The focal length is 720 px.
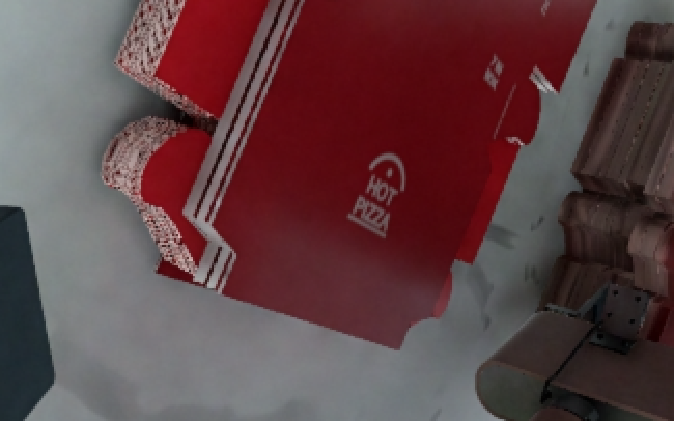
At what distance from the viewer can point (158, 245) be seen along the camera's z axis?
330mm

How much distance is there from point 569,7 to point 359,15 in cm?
19.8

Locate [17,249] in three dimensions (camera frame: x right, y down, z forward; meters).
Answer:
(-0.032, 0.004, 0.077)

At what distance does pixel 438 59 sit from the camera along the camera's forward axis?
0.373 m

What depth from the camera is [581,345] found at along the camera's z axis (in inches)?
18.39

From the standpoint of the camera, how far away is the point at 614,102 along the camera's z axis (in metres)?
0.629

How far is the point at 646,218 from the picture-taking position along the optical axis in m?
0.536

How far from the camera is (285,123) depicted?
30.6 centimetres

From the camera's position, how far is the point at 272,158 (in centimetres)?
30.6

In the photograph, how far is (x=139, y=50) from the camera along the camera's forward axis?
0.953 feet

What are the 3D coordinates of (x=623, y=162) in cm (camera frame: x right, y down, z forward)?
(24.9, -4.1, 60.4)

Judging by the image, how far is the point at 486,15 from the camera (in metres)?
0.395

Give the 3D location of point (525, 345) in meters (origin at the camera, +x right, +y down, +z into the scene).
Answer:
(0.133, 0.094, 0.480)
